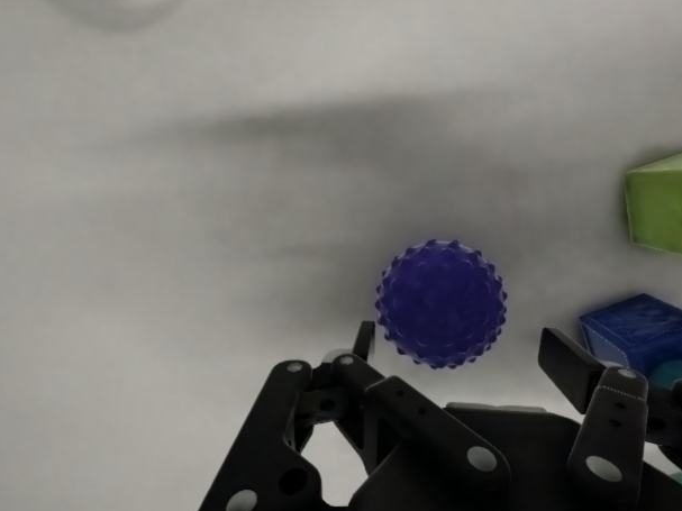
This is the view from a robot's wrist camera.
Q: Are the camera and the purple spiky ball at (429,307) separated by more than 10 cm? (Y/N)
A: Y
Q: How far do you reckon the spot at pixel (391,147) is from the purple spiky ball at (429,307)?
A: 12.3 cm
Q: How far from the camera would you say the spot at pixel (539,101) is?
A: 18.5 cm
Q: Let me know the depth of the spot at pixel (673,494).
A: 5.1 cm
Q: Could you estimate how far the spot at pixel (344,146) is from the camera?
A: 21.7 cm
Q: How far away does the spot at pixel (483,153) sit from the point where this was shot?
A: 20.0 cm
